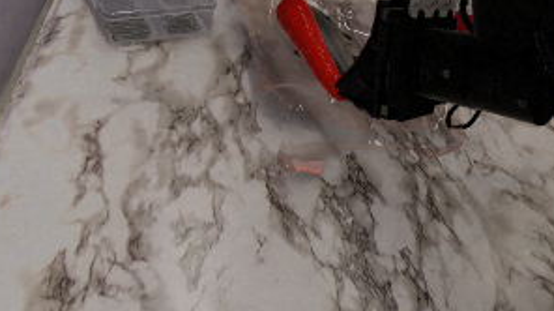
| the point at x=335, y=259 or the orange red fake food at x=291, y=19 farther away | the orange red fake food at x=291, y=19 |
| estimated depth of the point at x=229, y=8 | 67 cm |
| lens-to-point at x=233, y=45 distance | 61 cm |
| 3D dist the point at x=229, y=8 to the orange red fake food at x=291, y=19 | 18 cm |
